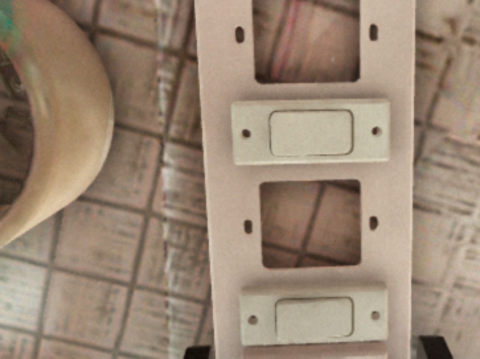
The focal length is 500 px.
[request] Must the end effector translate rightward to align with the clear tape roll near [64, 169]?
A: No
B: Yes
[reply] A: No
[request] How much approach distance remains between the fingertips and pixel [337, 250]?
A: 2 centimetres
B: 5 centimetres
C: 10 centimetres
D: 22 centimetres
[reply] B: 5 centimetres
[request] Looking at the image, is pixel [337, 250] situated on the gripper's left or right?
A: left
B: right
[reply] B: right
[request] From the tips of the fingers, how far is it to pixel [216, 297]?
A: 8 centimetres
B: 5 centimetres
C: 3 centimetres
D: 14 centimetres
[reply] B: 5 centimetres
[request] Question for the scene: gripper goes 3 centimetres ahead in its facing direction — is pixel [122, 44] still beyond it?
A: No
B: Yes
[reply] B: Yes
